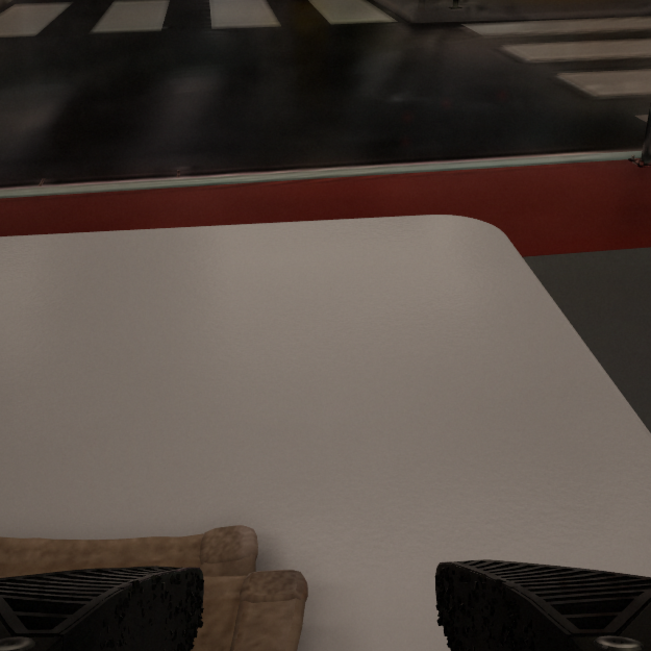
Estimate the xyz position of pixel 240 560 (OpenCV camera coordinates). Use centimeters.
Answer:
(-2.6, 7.2, 24.7)

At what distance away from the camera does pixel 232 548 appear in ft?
0.823

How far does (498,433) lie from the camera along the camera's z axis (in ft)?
1.018

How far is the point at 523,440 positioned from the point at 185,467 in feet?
0.418

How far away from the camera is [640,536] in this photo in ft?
0.859

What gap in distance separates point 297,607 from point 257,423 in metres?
0.109

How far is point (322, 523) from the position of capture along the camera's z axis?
0.270 m

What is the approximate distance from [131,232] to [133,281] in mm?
70

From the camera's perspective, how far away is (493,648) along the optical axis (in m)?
0.122

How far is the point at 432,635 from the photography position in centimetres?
23.0

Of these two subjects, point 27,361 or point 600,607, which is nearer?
point 600,607

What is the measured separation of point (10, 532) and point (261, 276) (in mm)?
203

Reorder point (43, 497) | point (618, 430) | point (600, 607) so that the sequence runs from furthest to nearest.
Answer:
point (618, 430) > point (43, 497) > point (600, 607)

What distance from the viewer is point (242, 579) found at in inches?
9.14

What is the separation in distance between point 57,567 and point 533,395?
0.634 ft

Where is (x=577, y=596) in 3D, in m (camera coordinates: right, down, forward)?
(0.034, 0.037, 0.110)

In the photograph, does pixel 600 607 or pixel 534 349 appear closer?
pixel 600 607

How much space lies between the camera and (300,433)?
0.313 meters

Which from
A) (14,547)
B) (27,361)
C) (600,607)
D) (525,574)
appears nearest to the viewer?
(600,607)

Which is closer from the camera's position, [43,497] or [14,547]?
[14,547]

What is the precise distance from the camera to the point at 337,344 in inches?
14.61

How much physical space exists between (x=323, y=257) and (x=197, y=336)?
0.105 m

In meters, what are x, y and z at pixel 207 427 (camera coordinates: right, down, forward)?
(-0.046, 0.040, 0.318)
